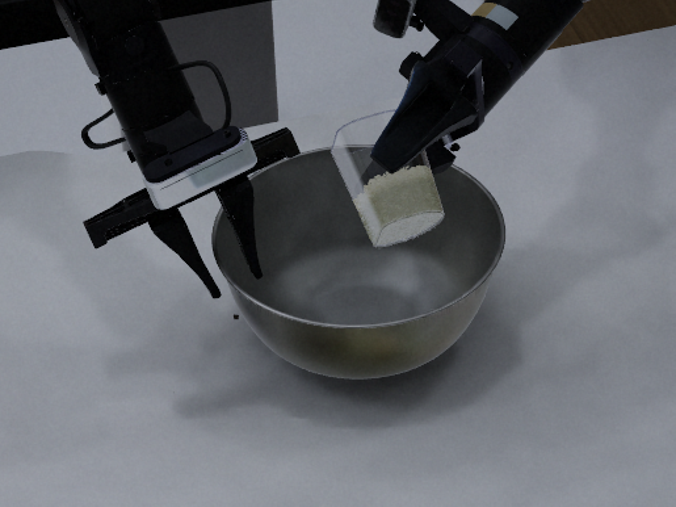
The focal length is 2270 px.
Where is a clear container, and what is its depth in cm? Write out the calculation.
Pixel: (386, 202)
Opposite edges: (350, 195), (427, 159)
Size in pixels = √((427 − 350)² + (195 − 159)²) = 85 px
Actual size ≈ 6.2 cm
Depth = focal length × actual size ÷ size in pixels = 2270 × 6.2 ÷ 85 = 165.6 cm
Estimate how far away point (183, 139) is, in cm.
157.7
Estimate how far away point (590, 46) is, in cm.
202.0
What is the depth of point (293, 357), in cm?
166.2
